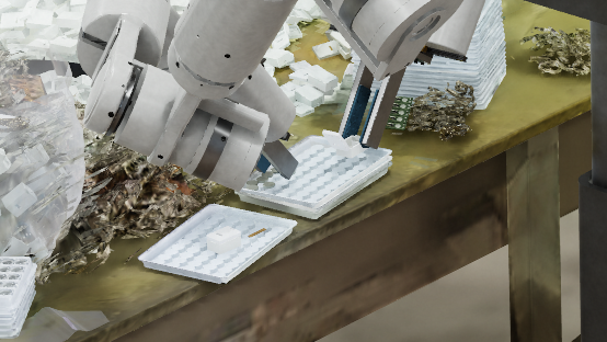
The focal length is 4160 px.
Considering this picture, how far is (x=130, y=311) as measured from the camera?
3.663 meters

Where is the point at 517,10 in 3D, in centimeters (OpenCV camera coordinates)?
(21.8, -16.4, 425.4)

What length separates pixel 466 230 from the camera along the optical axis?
13.349 ft

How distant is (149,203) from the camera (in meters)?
3.828

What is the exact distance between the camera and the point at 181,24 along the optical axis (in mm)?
3269

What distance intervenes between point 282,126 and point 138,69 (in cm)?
37.2

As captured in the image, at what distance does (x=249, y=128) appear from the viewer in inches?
132.35

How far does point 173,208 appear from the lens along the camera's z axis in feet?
12.571

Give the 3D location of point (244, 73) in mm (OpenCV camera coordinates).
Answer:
(-46, -76, 3276)

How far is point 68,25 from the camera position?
4095 millimetres

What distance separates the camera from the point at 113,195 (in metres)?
3.813

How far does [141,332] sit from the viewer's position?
3767 millimetres

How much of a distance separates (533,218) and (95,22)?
2.572ft

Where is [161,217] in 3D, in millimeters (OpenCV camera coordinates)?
(-130, 43, 3818)
